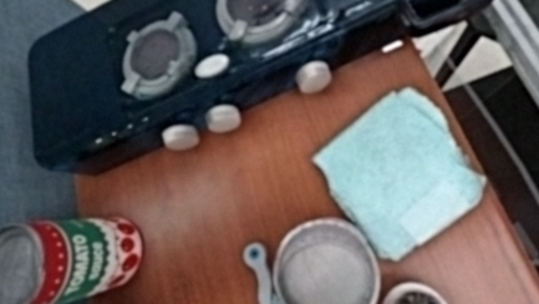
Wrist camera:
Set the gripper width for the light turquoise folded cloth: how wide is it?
Approx. 4.1 in
